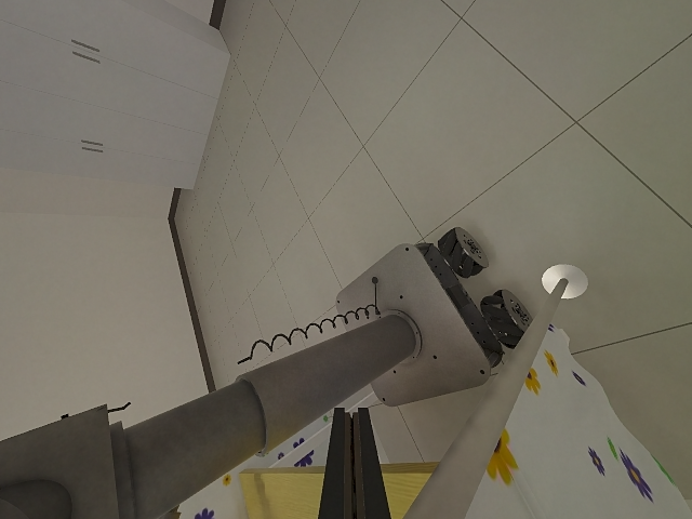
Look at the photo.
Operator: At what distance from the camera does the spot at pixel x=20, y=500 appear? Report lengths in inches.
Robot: 8.7 inches
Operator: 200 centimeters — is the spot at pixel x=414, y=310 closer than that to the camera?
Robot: yep
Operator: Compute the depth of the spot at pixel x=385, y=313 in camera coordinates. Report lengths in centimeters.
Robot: 92.0 centimeters
